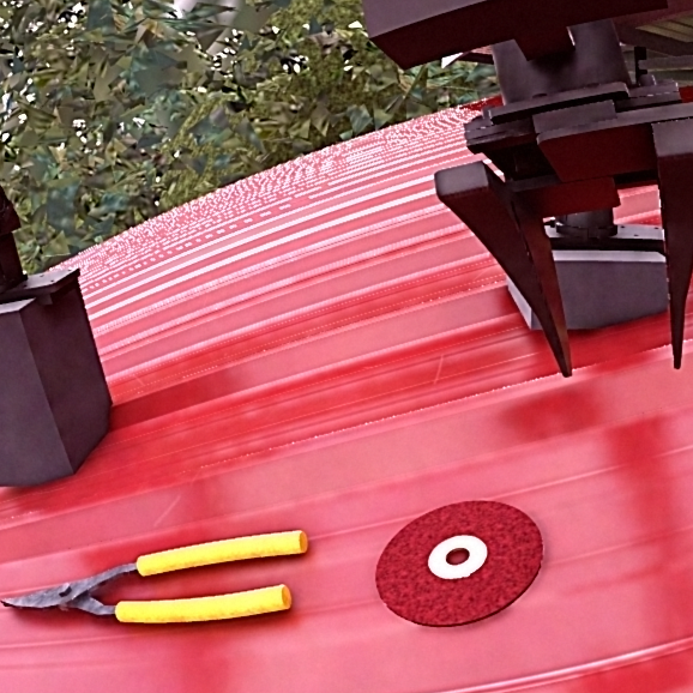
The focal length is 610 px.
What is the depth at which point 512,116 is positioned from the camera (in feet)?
0.660

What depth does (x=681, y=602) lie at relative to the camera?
0.830 feet

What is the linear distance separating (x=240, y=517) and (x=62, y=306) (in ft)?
1.264

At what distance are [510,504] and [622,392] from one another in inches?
5.00

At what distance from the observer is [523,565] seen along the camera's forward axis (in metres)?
0.315

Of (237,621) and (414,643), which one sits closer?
(414,643)

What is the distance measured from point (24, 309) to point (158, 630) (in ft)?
1.312

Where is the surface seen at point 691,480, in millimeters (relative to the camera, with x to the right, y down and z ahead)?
(216, 75, 329)

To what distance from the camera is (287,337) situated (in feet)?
2.786

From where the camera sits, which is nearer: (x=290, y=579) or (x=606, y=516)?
(x=606, y=516)

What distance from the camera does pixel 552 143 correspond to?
19.4cm

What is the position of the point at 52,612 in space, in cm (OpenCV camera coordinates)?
(-24.4, 21.4, 42.3)

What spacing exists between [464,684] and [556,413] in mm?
223

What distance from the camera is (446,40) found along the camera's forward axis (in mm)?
175

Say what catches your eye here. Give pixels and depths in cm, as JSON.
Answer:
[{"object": "cutting disc", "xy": [415, 549], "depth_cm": 35.9}]

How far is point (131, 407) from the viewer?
76.7 cm

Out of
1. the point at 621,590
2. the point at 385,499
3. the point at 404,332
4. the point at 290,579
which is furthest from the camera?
the point at 404,332

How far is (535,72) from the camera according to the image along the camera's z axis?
0.215m
